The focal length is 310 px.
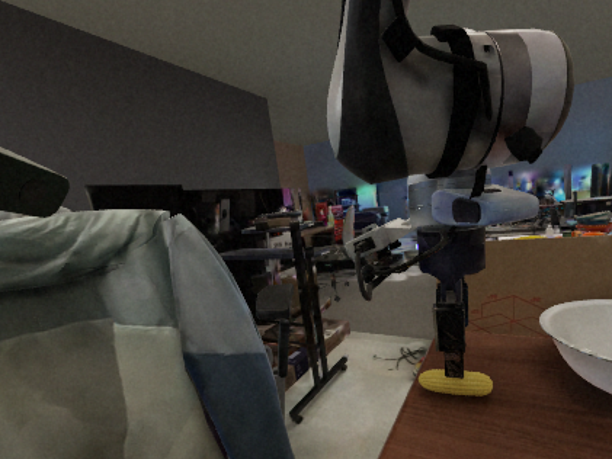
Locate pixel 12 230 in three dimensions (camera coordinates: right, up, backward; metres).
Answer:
(-0.426, -0.010, -0.532)

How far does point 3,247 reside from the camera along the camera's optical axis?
0.514 meters

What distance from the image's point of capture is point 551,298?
458 millimetres

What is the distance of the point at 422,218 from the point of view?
321 mm

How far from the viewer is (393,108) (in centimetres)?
20.6

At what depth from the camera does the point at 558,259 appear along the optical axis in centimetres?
45.8

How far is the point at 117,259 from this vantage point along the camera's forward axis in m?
0.538

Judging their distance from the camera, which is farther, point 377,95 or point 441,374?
point 441,374

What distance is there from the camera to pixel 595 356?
267 millimetres

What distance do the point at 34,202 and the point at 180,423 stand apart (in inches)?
15.51

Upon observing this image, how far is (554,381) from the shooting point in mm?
335

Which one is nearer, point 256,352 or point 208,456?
point 208,456

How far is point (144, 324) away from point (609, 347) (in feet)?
2.235

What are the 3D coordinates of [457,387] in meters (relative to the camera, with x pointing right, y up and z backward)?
(0.189, -0.196, -0.337)

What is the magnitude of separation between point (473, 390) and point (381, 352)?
5.924 ft

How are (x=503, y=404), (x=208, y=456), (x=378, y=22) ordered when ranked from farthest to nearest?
(x=208, y=456) > (x=503, y=404) > (x=378, y=22)

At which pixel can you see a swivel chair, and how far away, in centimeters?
[268, 305], 78.2 centimeters

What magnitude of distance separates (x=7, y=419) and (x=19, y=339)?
0.110 m

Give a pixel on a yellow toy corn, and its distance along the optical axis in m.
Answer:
(431,381), 0.354 m
